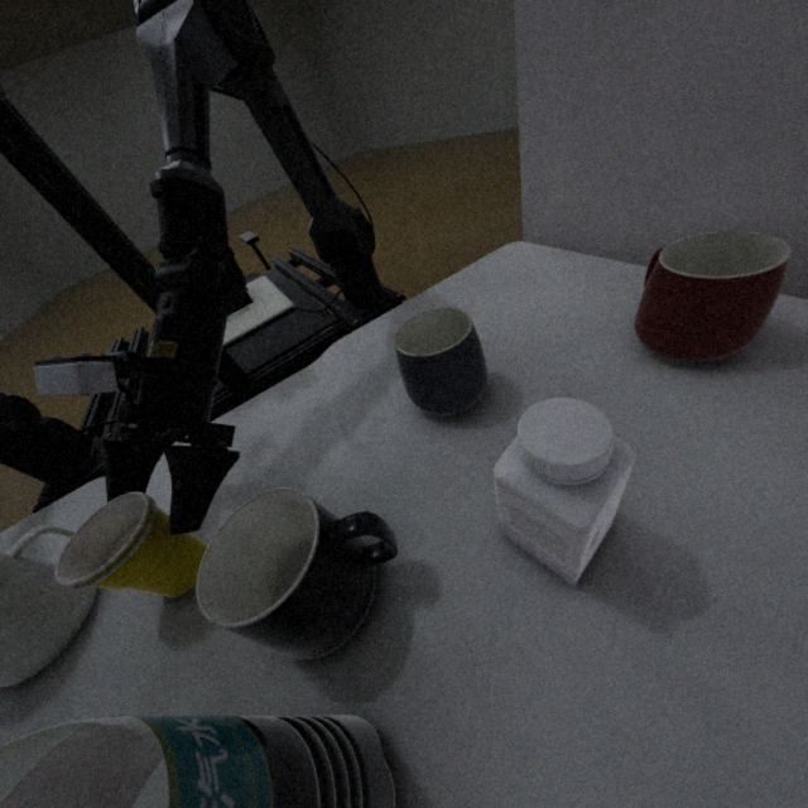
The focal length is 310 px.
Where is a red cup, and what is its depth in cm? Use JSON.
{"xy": [732, 289], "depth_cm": 23.8}
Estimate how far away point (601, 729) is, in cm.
16.4
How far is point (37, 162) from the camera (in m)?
0.382
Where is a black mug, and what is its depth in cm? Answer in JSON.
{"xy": [268, 591], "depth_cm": 25.3}
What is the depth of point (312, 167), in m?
0.445
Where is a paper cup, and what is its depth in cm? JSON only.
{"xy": [97, 538], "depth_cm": 27.0}
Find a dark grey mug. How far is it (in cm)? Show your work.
Location: (447, 341)
Opposite edges: (428, 310), (454, 413)
Span in the image = √((454 − 428)² + (413 − 310)²) = 106 px
Actual span ≈ 11.3 cm
Distance from the camera = focal length × actual span ÷ span in the image = 310 × 11.3 ÷ 106 = 33.0 cm
